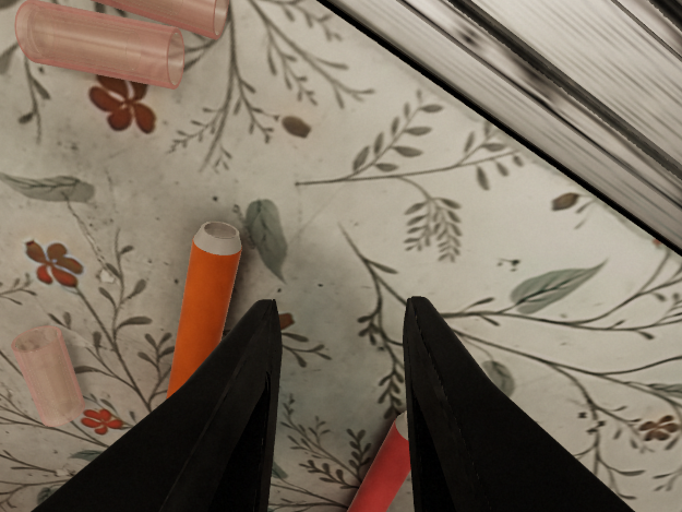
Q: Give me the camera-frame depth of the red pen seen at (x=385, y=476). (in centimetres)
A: Close to 19 cm.
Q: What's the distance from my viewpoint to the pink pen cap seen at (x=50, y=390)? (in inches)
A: That's 6 in.
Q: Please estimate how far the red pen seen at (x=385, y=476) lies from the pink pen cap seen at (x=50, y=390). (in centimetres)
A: ~13 cm
